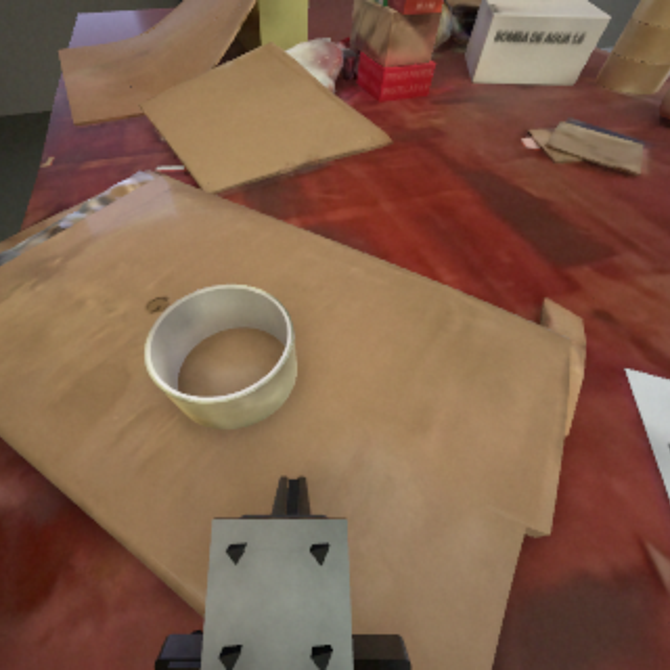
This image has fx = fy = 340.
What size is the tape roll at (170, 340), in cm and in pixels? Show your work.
Real span ≈ 8.7 cm
Edge pixels: (144, 356), (295, 356)
Span in pixels = 295 - 144 = 151 px
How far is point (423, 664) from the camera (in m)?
0.16
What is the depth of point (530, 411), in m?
0.24
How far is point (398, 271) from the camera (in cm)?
32.5
